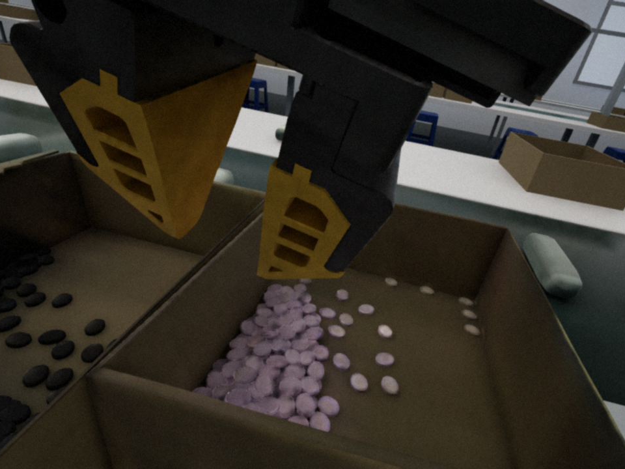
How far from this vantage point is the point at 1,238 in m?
0.254

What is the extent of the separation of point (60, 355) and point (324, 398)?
0.484 ft

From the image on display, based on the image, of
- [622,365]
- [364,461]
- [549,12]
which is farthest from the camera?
[622,365]

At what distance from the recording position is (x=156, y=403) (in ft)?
0.371

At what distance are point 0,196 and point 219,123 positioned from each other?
0.227 m

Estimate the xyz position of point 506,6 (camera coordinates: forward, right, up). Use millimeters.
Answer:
(43, 26, 30)

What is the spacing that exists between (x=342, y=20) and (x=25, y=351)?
0.781 feet

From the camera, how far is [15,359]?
199mm

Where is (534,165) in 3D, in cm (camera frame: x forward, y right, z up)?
(58.3, 40.3, 12.4)

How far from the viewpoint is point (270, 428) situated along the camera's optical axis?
0.104 m

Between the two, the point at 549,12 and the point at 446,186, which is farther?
the point at 446,186

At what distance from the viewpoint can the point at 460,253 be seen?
272 mm

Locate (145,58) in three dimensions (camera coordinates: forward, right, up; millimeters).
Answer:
(68, -31, 33)

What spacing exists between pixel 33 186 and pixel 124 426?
0.223m

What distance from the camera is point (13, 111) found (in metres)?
0.635

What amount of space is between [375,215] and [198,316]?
0.437 ft

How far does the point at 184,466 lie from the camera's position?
127mm

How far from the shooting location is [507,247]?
0.797 feet

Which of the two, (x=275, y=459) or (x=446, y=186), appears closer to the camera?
(x=275, y=459)

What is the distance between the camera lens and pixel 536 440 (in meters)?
0.153

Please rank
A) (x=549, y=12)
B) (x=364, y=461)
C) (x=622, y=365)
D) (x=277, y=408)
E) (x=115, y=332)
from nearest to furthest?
(x=549, y=12) < (x=364, y=461) < (x=277, y=408) < (x=115, y=332) < (x=622, y=365)

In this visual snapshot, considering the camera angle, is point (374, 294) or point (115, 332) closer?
point (115, 332)

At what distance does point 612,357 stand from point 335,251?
29.8 cm
